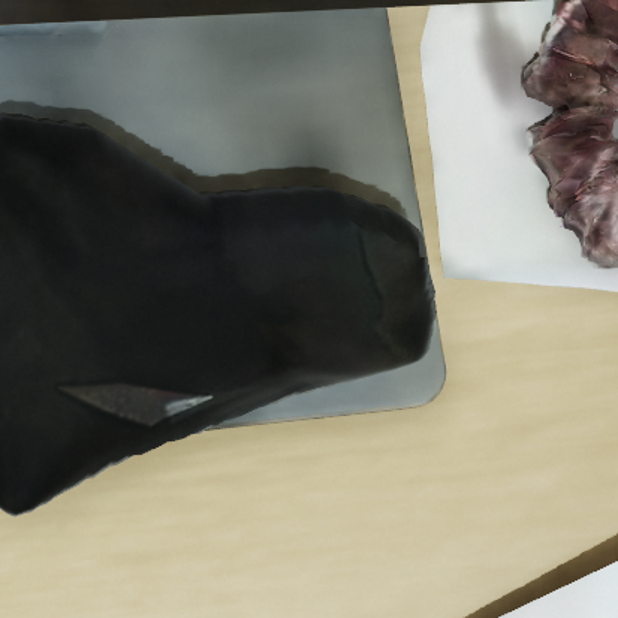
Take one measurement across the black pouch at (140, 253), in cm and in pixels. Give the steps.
True size ≈ 9.5 cm
Edge pixels: (90, 125), (208, 427)
Size in pixels = √((208 − 90)² + (427 − 125)²) = 324 px
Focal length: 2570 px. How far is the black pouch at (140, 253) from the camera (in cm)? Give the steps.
Depth = focal length × true size ÷ size in pixels = 2570 × 9.5 ÷ 324 = 75.4 cm
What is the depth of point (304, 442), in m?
0.779
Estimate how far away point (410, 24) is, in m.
0.829
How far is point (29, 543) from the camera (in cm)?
76.8
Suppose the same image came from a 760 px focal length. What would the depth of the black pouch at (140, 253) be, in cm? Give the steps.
Depth = focal length × true size ÷ size in pixels = 760 × 9.5 ÷ 324 = 22.3 cm
